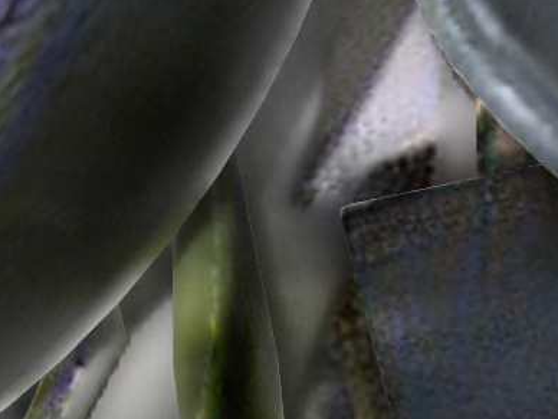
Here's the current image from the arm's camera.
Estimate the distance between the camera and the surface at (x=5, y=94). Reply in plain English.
9.9 cm or so.
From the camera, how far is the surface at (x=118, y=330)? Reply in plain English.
Roughly 18.1 cm from the viewpoint.
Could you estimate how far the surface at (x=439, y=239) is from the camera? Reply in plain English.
Roughly 15.3 cm.
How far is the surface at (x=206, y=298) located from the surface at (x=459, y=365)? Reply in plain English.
~4.8 cm
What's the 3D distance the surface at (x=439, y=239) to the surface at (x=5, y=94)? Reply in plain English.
About 8.3 cm, straight-line.
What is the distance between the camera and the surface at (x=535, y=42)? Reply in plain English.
Roughly 14.7 cm.
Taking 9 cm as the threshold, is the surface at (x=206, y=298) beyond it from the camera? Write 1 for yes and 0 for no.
1
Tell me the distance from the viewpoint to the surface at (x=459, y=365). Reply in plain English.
The depth is 14.6 cm.
